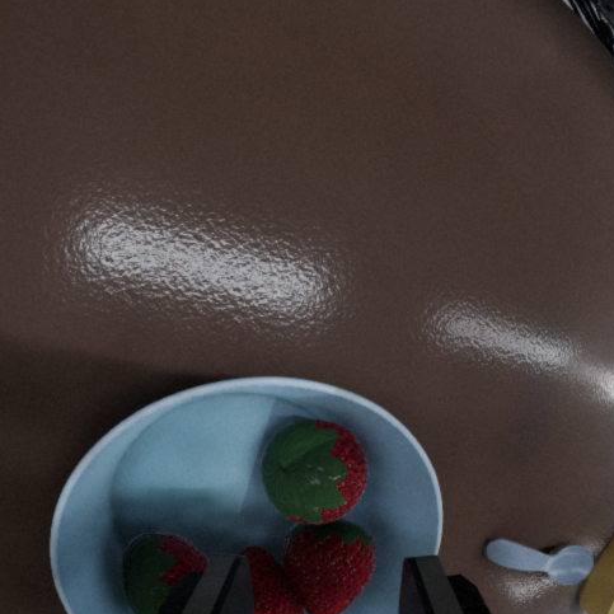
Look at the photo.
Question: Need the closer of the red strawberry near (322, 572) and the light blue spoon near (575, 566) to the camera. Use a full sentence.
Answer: Between the red strawberry near (322, 572) and the light blue spoon near (575, 566), the one more in the foreground is the red strawberry.

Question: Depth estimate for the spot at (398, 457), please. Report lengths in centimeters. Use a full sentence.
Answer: Along the camera's viewing axis, the spot at (398, 457) is 11 centimeters out.

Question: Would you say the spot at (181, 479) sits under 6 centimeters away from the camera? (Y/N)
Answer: N

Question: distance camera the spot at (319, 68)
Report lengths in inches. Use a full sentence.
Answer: In camera coordinates, the spot at (319, 68) has a depth of 6 inches.

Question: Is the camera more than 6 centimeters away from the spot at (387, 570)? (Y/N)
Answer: Y

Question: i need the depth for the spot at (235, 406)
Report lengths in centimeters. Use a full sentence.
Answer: Relative to the camera, the spot at (235, 406) sits at a depth of 13 centimeters.

